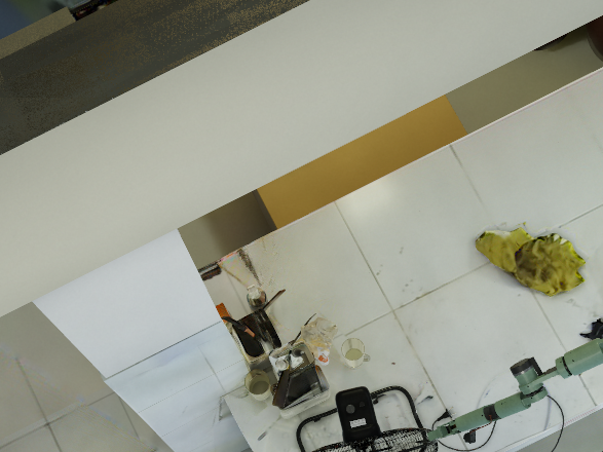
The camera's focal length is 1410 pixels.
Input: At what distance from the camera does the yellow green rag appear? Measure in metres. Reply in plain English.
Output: The range from the camera to the yellow green rag is 4.28 m.
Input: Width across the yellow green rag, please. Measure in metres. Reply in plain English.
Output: Side to side, the width of the yellow green rag is about 0.16 m.
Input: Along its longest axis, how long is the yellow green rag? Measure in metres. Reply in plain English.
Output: The true length of the yellow green rag, not its pixel size, is 0.30 m.
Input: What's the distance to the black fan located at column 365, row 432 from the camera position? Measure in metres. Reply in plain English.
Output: The distance from the camera to the black fan located at column 365, row 432 comes out to 3.90 m.
